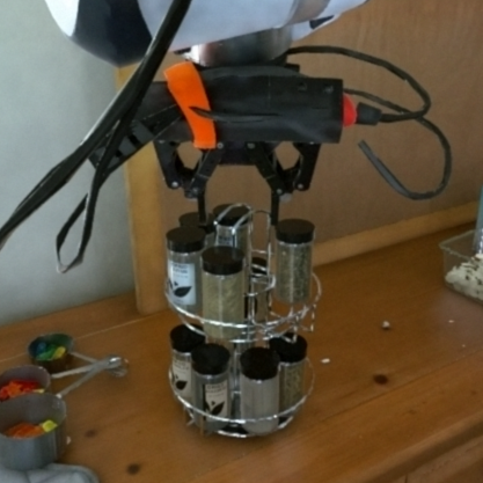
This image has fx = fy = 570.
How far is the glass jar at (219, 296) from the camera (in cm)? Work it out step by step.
True size ≈ 4.2 cm
Endpoints: (202, 296), (244, 296)
Size in the image = 244 - 202 = 42 px
Distance = focal length × true size / size in the image = 570 × 4.2 / 42 = 57.0 cm
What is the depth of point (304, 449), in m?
0.649
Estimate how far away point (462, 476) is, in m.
0.841
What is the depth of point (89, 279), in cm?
96.1
